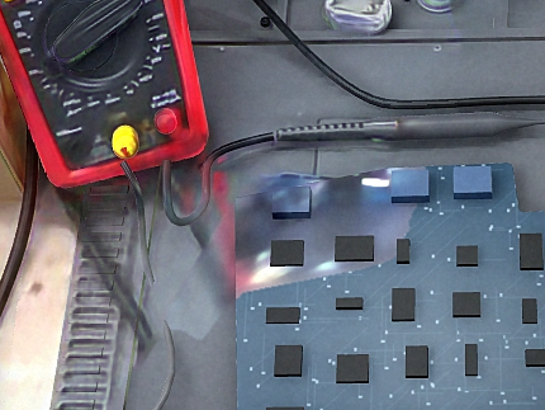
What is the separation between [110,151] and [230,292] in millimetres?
71

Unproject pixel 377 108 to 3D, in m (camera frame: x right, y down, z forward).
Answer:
(0.042, -0.039, 0.685)

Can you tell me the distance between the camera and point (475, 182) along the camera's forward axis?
0.653 meters

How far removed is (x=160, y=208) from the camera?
0.676m

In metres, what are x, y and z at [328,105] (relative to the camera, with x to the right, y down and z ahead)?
(0.023, -0.040, 0.689)

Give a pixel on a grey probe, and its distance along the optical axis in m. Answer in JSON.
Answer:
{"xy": [437, 131], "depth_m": 0.666}

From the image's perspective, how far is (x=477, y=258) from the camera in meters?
0.641

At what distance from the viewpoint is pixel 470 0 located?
0.705 meters

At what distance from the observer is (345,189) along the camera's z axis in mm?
664

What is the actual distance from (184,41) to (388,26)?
0.097 metres

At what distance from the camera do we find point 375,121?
670 millimetres

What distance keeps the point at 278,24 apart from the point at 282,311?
0.403ft

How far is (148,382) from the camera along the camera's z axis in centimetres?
64.0

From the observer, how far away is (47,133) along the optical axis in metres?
0.654

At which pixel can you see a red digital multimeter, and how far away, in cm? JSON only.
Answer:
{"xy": [57, 34], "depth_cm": 64.6}

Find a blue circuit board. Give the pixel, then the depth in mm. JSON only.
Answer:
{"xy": [507, 354], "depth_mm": 623}

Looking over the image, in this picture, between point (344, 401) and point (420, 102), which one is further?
point (420, 102)

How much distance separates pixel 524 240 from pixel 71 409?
0.593 feet
